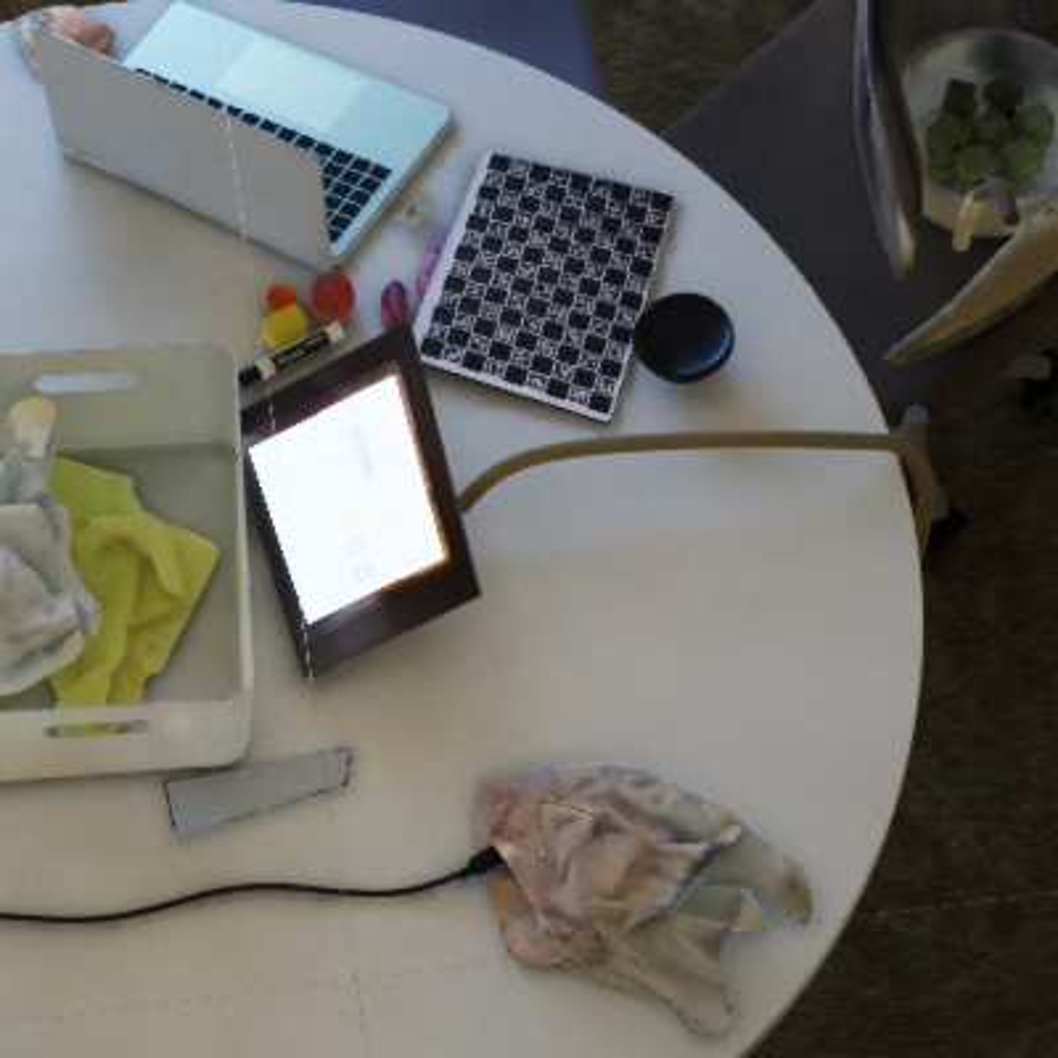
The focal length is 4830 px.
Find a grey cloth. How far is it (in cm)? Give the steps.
Location: (14, 630)
Edge pixels: (33, 396), (33, 685)
Span in pixels = 685 - 396 = 289 px
Real span ~ 27.9 cm
Distance from the camera = focal length * real span / span in pixels = 4830 * 27.9 / 289 = 466.3 cm
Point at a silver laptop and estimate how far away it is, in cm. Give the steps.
Location: (339, 157)
Edge pixels: (34, 46), (396, 193)
Span in pixels = sqrt((396 - 34)**2 + (193 - 46)**2) = 391 px
Real span ~ 39.4 cm
Distance from the camera = focal length * real span / span in pixels = 4830 * 39.4 / 391 = 486.7 cm
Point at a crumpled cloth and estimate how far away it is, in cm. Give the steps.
Location: (535, 887)
Edge pixels: (492, 868), (719, 853)
Span in pixels = sqrt((719 - 492)**2 + (868 - 853)**2) = 227 px
Real span ~ 21.3 cm
Distance from the camera = focal length * real span / span in pixels = 4830 * 21.3 / 227 = 453.2 cm
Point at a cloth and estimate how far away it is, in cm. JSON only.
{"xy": [689, 966], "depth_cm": 429.5}
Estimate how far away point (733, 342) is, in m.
4.62
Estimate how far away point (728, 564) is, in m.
4.55
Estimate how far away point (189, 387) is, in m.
4.56
